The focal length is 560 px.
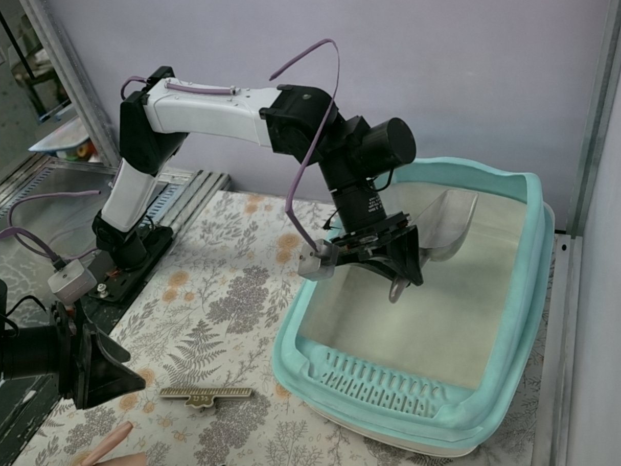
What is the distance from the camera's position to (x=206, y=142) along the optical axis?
1245 mm

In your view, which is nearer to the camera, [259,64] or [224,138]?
[259,64]

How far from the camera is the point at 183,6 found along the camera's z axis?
1.020m

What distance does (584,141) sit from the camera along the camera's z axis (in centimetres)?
88.2

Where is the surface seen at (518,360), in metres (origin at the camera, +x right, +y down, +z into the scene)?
(0.264, 0.162, 0.709)

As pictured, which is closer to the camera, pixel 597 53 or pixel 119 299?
pixel 597 53

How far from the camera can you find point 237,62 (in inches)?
41.76

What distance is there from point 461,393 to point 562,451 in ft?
0.558

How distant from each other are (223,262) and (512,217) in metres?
0.534

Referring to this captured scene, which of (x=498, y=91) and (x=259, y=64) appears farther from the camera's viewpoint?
(x=259, y=64)

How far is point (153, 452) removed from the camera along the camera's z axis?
0.812m

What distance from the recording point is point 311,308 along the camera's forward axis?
865 millimetres

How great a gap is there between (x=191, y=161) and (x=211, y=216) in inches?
7.60

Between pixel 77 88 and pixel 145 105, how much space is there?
0.624m

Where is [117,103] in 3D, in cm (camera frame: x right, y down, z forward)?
(-43.5, -29.1, 126.6)

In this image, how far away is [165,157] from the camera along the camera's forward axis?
2.597ft

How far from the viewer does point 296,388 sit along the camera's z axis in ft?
2.400
